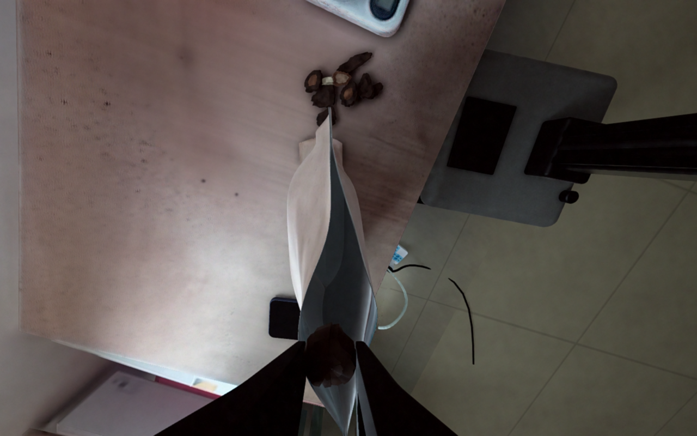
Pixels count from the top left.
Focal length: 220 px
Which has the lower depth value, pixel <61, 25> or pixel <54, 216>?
pixel <61, 25>
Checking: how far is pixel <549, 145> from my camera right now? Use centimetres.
62.6
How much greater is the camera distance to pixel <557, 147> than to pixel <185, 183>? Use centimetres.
29.1
